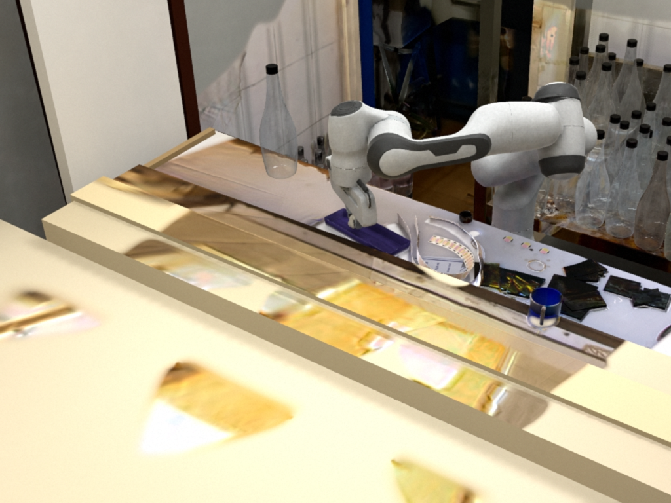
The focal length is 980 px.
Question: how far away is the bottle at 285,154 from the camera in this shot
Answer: Its depth is about 2.45 metres.

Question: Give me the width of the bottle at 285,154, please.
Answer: Maybe 0.09 metres.

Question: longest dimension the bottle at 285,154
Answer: I'd say 0.27 metres.

